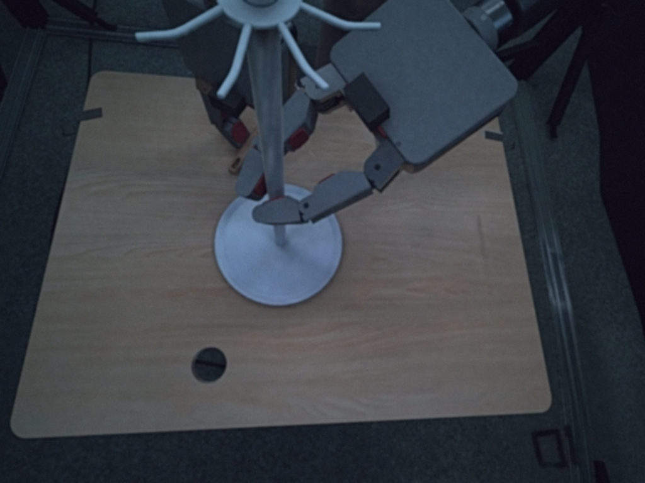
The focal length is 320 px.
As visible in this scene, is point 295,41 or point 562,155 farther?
point 562,155

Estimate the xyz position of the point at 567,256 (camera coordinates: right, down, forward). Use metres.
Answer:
(1.000, 0.063, 1.309)

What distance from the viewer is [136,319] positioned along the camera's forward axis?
1.570ft

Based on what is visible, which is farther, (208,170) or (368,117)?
(208,170)

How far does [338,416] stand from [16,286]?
1140mm

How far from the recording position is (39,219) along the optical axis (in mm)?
1083

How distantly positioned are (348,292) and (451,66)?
13.83 inches

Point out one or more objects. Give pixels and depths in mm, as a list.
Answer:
- white hook stand (276, 249): 524 mm

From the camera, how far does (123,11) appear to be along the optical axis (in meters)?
1.36

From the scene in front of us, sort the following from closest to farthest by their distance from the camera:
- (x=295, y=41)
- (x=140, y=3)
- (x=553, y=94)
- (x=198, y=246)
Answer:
1. (x=295, y=41)
2. (x=198, y=246)
3. (x=140, y=3)
4. (x=553, y=94)

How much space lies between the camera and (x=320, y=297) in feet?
1.72

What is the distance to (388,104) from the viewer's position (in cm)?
29.7

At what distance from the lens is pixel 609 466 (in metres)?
1.10

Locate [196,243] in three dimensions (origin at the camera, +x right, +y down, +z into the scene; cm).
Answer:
(-20.5, 0.3, 52.2)

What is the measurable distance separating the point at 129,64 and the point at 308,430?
1534mm

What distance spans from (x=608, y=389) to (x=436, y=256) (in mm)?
1162

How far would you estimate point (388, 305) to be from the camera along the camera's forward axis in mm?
534

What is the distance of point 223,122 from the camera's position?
0.53 meters
